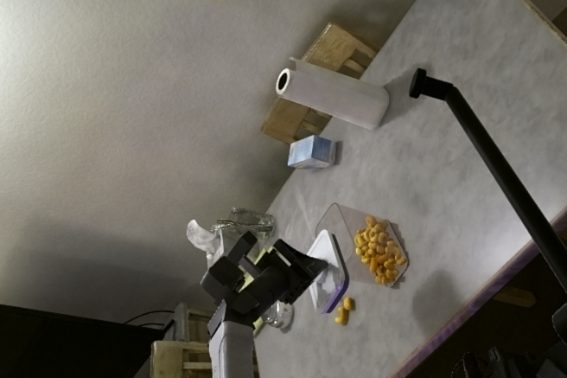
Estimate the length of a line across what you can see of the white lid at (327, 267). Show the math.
Real size ~ 16.4 cm
Edge pixels: (325, 230), (331, 312)
Size in pixels = sqrt((331 - 325)**2 + (312 - 230)**2) = 82 px
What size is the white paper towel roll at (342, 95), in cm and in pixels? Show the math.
Real size ~ 28.7 cm
Edge pixels: (280, 73), (385, 111)
Size in pixels = sqrt((385 - 280)**2 + (111 - 73)**2) = 112 px
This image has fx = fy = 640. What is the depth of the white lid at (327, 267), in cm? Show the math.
Distance = focal length * real size / size in pixels = 640 * 16.4 / 82 = 128.0 cm
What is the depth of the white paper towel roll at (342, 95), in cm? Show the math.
Distance = focal length * real size / size in pixels = 640 * 28.7 / 112 = 164.0 cm
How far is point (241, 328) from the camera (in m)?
1.021
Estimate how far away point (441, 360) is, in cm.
222.2
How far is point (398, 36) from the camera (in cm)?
167.5
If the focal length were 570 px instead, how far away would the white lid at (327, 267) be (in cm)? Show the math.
Distance = focal length * real size / size in pixels = 570 * 16.4 / 82 = 114.0 cm
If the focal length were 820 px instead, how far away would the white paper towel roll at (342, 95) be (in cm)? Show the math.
Distance = focal length * real size / size in pixels = 820 * 28.7 / 112 = 210.1 cm
